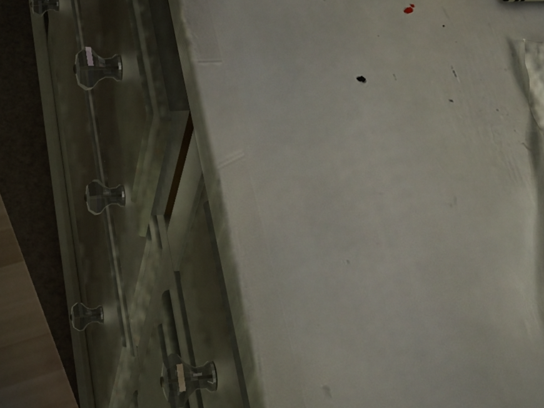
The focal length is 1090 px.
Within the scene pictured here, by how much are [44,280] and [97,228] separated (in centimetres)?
32.4

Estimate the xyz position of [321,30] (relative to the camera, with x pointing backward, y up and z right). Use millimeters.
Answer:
(-637, 101, 29)

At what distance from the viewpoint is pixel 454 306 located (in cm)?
55.9

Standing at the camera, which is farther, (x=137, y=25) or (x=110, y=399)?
(x=110, y=399)

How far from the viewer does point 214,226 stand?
1.889 feet

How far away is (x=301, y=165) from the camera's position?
1.917ft

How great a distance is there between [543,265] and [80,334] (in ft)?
3.048

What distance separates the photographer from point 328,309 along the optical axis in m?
0.543

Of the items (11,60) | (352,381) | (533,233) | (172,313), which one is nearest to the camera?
(352,381)

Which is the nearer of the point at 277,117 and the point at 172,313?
the point at 277,117

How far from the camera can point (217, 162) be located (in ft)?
1.884

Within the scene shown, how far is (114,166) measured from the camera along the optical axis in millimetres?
1019

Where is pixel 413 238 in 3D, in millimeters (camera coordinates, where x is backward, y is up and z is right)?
(-575, -18, 74)

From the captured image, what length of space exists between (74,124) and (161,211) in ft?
1.696

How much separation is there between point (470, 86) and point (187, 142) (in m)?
0.208

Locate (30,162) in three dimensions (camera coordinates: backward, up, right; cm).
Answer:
(-155.5, 5.9, -34.3)

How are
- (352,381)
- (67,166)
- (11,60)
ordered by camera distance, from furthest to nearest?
(11,60) > (67,166) > (352,381)

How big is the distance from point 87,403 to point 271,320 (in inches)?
35.00

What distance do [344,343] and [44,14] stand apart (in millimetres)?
1275

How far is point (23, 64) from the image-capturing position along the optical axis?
163.8 centimetres

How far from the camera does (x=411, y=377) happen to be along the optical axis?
20.99 inches

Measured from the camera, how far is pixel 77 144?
1292 millimetres

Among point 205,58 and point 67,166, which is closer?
point 205,58
